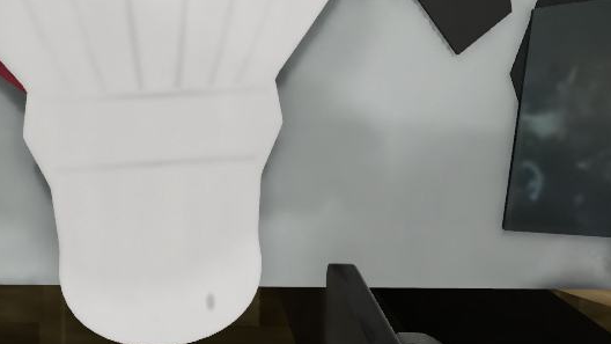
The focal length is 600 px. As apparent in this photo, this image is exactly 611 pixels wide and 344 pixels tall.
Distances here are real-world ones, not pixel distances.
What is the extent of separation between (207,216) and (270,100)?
0.04 meters

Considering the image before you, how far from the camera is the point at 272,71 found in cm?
19.9

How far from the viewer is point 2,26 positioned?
6.80 inches

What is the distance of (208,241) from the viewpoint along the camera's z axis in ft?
0.68

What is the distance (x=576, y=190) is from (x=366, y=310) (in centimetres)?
13.8

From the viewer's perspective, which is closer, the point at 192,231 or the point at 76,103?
the point at 76,103

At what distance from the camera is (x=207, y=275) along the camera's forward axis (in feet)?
0.69

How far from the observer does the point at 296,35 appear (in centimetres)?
19.8

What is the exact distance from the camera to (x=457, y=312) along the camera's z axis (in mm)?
389

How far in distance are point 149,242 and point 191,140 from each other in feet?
0.12

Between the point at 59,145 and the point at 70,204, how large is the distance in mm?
20

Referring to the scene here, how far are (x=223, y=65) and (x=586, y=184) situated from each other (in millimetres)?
139

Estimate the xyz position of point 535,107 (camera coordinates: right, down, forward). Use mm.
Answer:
(79, -24, 229)

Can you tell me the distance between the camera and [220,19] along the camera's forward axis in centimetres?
19.0

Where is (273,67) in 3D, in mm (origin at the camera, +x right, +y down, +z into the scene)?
(-11, -34, 199)

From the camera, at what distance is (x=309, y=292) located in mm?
565

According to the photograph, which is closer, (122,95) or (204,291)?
(122,95)

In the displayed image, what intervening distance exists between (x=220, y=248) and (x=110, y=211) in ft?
0.13

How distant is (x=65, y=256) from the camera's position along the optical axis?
19.6cm

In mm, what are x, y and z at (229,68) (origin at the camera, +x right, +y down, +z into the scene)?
(-25, -34, 195)
